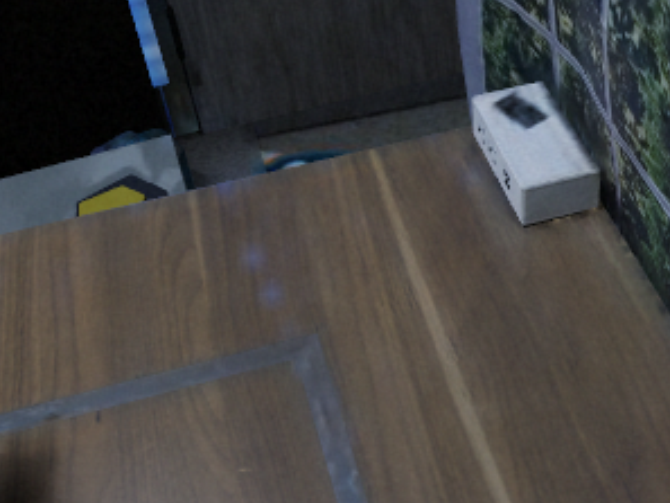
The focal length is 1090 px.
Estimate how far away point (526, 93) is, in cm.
101.2
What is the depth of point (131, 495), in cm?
75.6
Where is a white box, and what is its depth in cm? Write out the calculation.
Location: (531, 145)
Opposite edges: (495, 173), (575, 130)
Apparent size = sqrt((575 - 495)**2 + (173 - 130)**2) = 91 px
Actual size ~ 8.1 cm
Depth = focal length * actual size / apparent size = 1090 * 8.1 / 91 = 97.0 cm
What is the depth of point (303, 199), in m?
0.984
